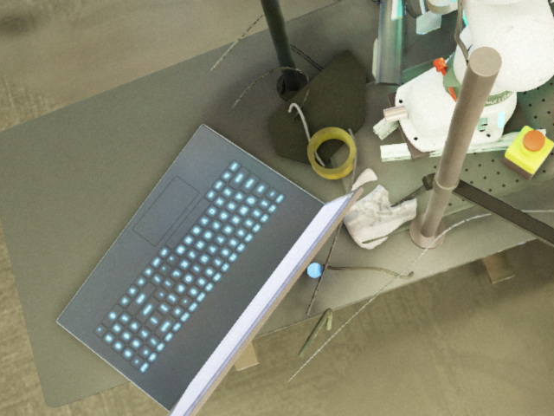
greater camera distance (the laptop at <151, 280>, the surface at <135, 415>): the surface at <135, 415>
the surface at <447, 341> vs the yellow stop switch at <529, 152> nearer: the yellow stop switch at <529, 152>
the surface at <196, 409> depth estimate: 1.00m
the surface at <174, 239> depth: 1.38m
